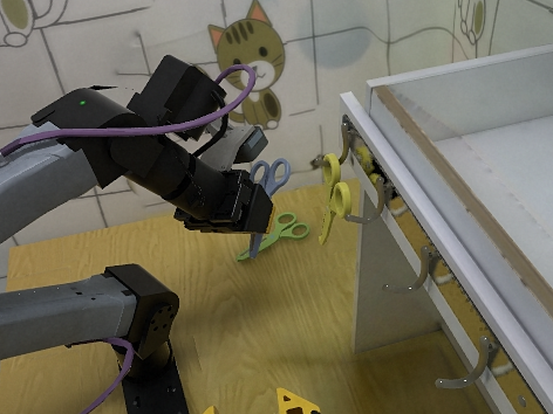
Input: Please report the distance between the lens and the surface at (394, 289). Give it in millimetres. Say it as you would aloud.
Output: four hundred nine millimetres
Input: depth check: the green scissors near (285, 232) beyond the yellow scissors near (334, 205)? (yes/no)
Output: yes
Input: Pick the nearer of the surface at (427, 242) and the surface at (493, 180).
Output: the surface at (427, 242)
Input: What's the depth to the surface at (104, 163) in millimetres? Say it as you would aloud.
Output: five hundred three millimetres
